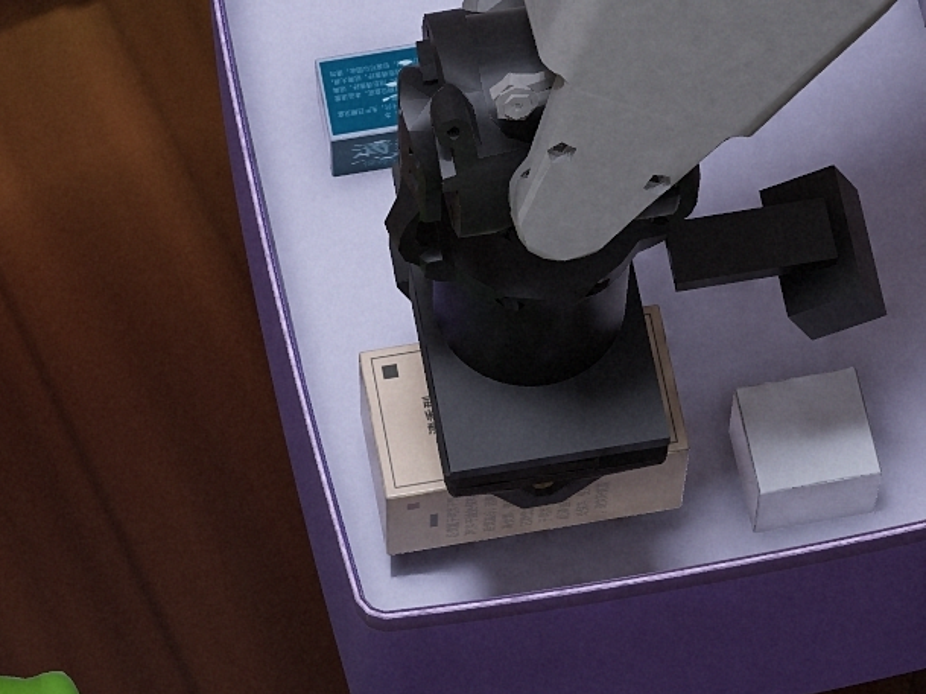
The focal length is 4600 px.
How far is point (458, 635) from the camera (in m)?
1.369
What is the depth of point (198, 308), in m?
2.065
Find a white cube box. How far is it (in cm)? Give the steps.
Position in the image: (795, 445)
Endpoints: (792, 378), (818, 521)
Size in the image = √((818 − 792)² + (521 − 378)²) = 145 px
Actual size ≈ 4.9 cm
Depth = focal length × actual size ÷ size in the image = 4600 × 4.9 ÷ 145 = 155.4 cm
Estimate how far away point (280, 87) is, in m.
1.556
